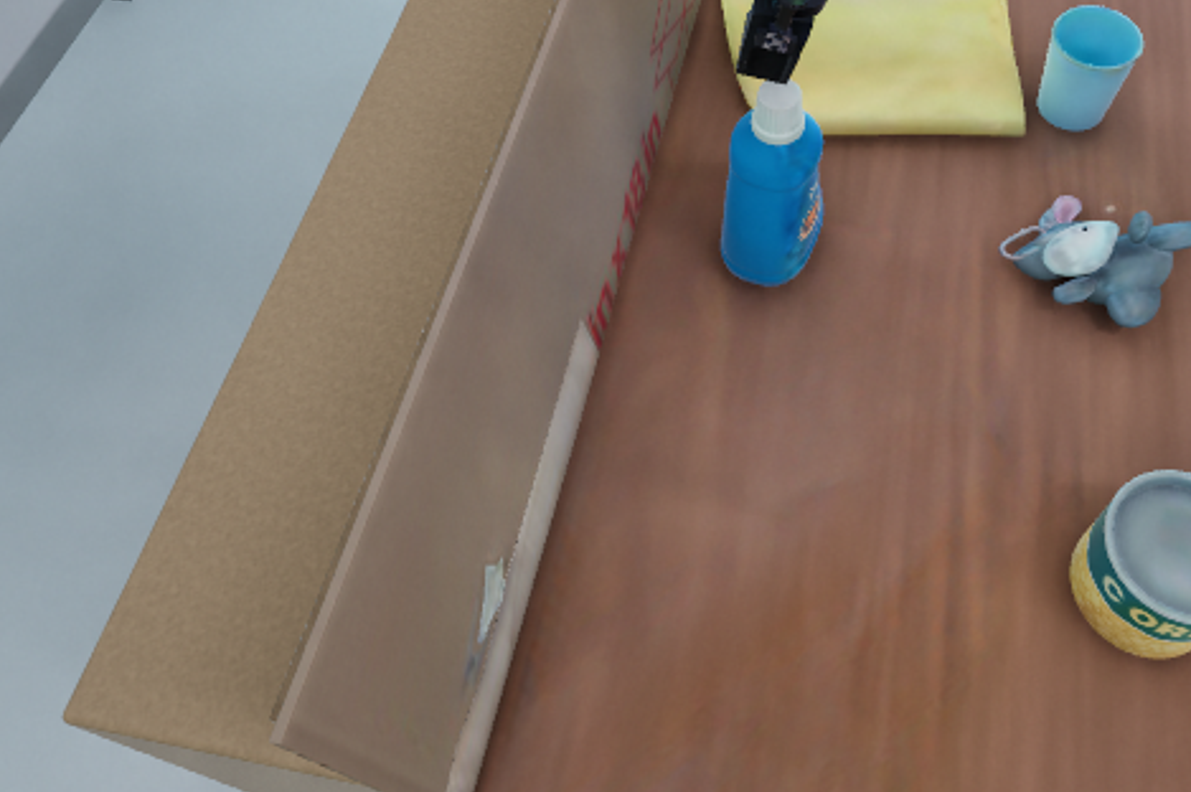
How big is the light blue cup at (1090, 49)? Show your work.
Physical size ≈ 7.3 cm
Opposite edges: (1048, 121), (1114, 10)
Apparent size = √((1114 - 1048)² + (121 - 10)²) = 129 px
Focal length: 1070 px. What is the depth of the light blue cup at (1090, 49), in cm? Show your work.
Distance from the camera = focal length × physical size / apparent size = 1070 × 7.3 / 129 = 60.6 cm
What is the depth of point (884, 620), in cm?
48.6
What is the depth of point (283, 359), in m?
0.59
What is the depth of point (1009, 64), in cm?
66.6
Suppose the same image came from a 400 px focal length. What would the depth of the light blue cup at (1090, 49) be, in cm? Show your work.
Distance from the camera = focal length × physical size / apparent size = 400 × 7.3 / 129 = 22.6 cm
